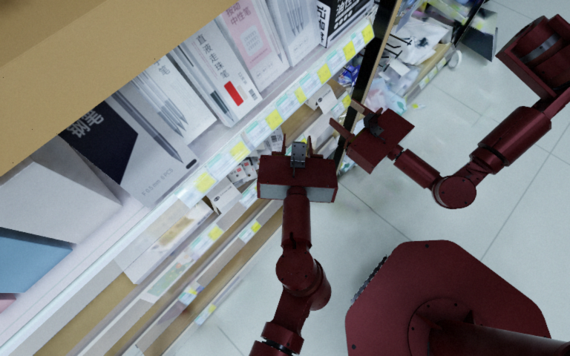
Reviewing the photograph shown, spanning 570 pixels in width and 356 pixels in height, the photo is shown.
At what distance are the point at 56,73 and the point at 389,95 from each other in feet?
4.236

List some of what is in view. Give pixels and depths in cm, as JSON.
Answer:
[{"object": "white pen box", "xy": [213, 79], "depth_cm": 40.3}]

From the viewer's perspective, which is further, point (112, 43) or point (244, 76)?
point (244, 76)

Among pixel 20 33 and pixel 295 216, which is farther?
pixel 295 216

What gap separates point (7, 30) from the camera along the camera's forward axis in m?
0.195

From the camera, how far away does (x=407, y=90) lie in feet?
4.397

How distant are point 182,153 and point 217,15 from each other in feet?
0.678

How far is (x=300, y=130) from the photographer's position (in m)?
0.689

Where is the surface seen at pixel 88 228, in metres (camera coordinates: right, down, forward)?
(-0.268, 0.068, 0.384)

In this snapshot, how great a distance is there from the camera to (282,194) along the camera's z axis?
1.656 ft

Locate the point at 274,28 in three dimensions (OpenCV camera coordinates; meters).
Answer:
(-0.017, -0.233, 0.437)

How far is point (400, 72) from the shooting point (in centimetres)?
125.0

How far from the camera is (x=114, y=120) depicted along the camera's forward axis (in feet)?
1.129

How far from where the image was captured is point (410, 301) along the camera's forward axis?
906 mm

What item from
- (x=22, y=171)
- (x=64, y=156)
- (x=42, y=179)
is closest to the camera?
(x=22, y=171)

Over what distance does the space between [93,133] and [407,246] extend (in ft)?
3.131

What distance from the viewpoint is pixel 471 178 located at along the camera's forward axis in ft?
1.636

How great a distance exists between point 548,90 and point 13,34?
72.1cm
